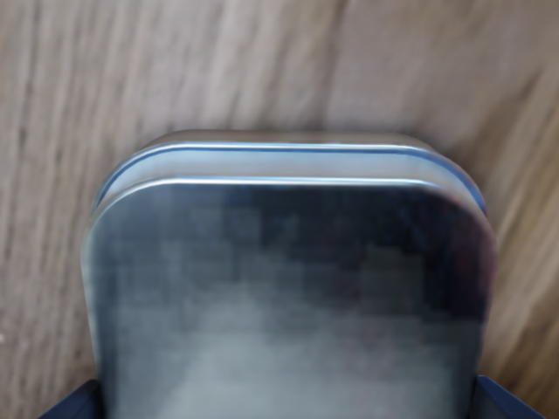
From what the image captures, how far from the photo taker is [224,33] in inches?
3.80

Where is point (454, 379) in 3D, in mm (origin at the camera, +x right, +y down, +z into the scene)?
(27, 27, 98)

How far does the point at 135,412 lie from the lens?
0.333 ft

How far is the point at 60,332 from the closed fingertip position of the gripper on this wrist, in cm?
4.6

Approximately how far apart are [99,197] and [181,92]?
0.021 metres

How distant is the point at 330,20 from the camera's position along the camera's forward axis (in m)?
0.095

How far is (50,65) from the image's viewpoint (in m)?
0.099

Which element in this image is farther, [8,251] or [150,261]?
[8,251]

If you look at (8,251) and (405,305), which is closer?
(405,305)

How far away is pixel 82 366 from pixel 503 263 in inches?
3.30

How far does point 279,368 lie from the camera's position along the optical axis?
9.7cm

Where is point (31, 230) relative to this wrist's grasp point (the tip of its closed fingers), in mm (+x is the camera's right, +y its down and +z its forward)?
(-45, -31, 1)

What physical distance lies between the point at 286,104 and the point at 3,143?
4.8 centimetres

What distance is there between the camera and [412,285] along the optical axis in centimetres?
9.0

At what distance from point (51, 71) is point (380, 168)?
54mm

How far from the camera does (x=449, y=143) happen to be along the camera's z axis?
104 millimetres

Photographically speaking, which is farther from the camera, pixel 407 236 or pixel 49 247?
pixel 49 247

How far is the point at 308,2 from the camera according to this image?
94mm

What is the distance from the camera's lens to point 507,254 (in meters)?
0.113

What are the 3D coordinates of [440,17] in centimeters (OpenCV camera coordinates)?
(2.4, -2.9, 9.5)

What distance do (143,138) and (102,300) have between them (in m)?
0.028

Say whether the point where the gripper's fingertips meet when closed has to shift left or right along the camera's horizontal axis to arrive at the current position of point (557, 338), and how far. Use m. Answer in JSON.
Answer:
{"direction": "right", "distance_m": 0.053}

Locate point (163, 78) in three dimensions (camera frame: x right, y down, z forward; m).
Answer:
(-0.018, -0.021, 0.100)
